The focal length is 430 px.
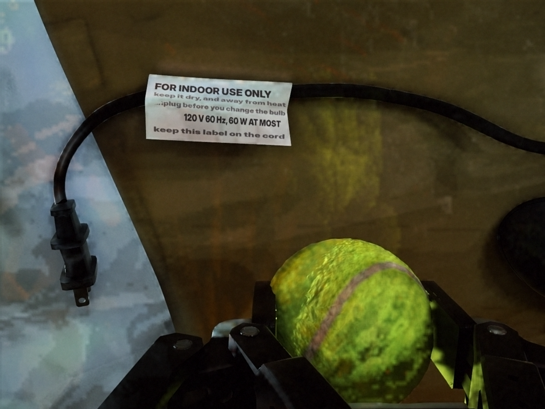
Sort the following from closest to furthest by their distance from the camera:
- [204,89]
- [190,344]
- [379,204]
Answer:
[190,344], [204,89], [379,204]

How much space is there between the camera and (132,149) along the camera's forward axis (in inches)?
8.55

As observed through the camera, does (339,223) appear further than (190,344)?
Yes

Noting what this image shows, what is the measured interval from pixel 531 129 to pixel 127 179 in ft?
0.68

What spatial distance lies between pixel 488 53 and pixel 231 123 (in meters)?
0.12

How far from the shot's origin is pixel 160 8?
189 millimetres

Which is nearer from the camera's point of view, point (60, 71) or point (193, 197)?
point (60, 71)

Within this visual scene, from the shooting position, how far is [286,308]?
5.51 inches

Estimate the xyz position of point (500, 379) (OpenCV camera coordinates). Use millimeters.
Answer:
(49, 38, 93)

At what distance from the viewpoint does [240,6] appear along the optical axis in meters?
0.19

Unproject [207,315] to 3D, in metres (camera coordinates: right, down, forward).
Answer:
(-0.040, 0.068, 0.266)

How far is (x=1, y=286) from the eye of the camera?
25.1cm

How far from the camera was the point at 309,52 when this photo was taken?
198mm

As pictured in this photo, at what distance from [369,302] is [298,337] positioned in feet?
0.08

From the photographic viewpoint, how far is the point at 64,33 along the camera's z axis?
19.2 centimetres

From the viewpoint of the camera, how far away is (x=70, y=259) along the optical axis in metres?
0.22
